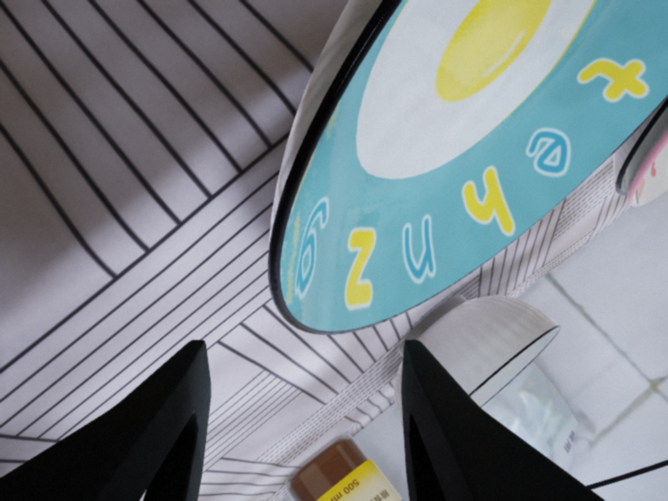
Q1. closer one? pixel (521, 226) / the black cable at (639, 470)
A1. That's pixel (521, 226).

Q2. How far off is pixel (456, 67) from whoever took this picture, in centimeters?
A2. 19.3cm from the camera.

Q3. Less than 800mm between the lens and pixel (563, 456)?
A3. yes

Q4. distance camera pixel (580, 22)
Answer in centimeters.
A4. About 22.5cm.

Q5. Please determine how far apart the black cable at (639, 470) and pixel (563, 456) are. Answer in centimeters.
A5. My estimate is 9.0cm.

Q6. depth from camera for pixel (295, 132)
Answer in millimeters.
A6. It's roughly 127mm from the lens.

